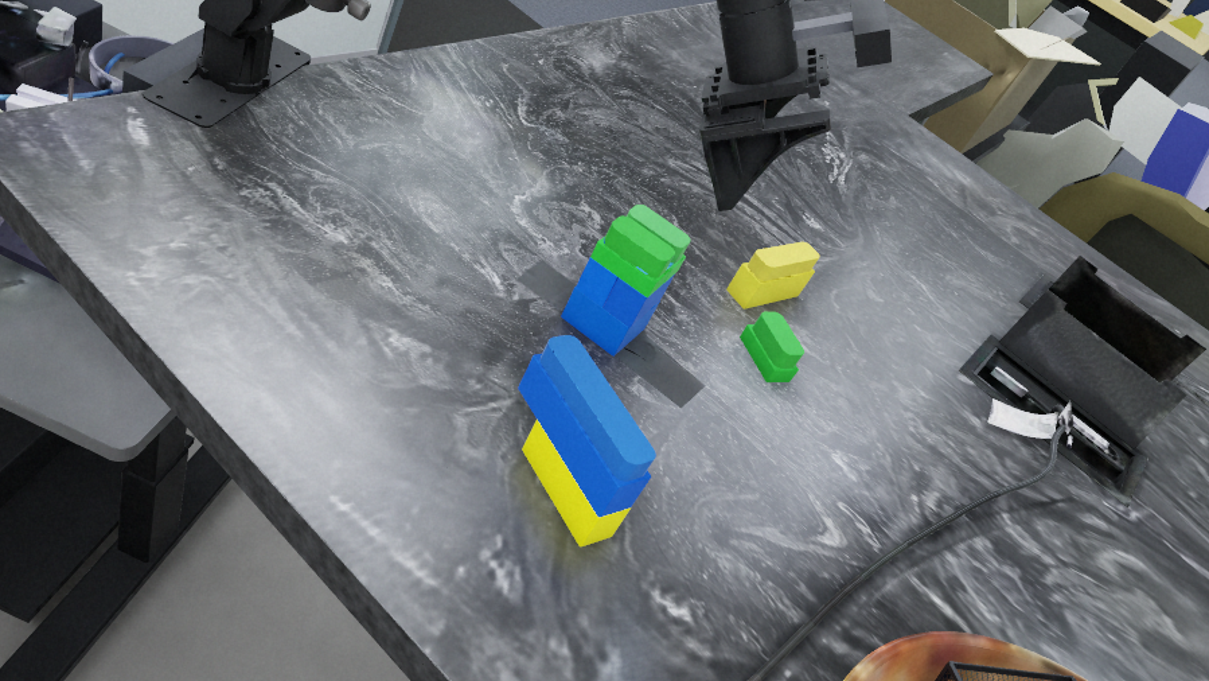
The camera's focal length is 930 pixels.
**Question:** length the blue stepped toy block at (591, 436) please
**Answer:** 5.1 inches

**Question:** Report the depth value at the blue stepped toy block at (591, 436).
**Answer:** 26.0 inches

